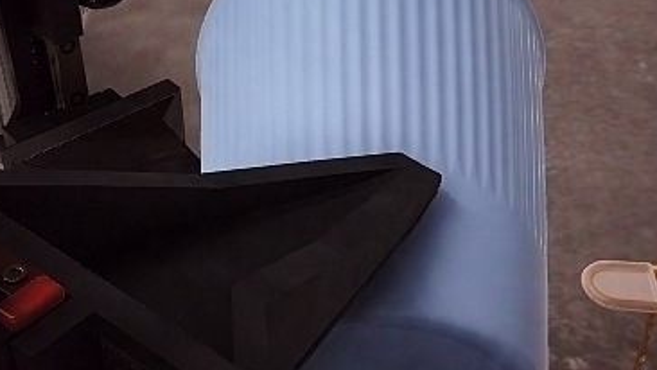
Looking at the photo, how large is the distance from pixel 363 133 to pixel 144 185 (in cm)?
4.9

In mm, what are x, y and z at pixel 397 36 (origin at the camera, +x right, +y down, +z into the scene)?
(13, -28, 203)

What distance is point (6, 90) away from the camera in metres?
1.764

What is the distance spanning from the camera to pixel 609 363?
490 millimetres

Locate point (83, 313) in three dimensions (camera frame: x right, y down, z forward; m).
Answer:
(-0.023, 0.012, 0.103)

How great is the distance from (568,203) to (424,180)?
0.425m

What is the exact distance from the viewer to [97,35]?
71.6 cm

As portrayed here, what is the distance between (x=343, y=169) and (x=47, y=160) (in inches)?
7.02

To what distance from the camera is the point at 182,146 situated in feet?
1.063

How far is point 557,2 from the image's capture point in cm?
74.7

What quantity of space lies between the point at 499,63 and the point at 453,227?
0.172ft

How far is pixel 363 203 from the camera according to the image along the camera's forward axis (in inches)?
6.24

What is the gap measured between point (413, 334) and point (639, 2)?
0.639 m

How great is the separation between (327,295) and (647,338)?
24.4cm

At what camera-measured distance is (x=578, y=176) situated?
59.7 cm

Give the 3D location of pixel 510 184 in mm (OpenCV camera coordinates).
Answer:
(33, 0, 190)

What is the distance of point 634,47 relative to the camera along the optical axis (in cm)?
70.1

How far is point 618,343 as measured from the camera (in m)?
0.500
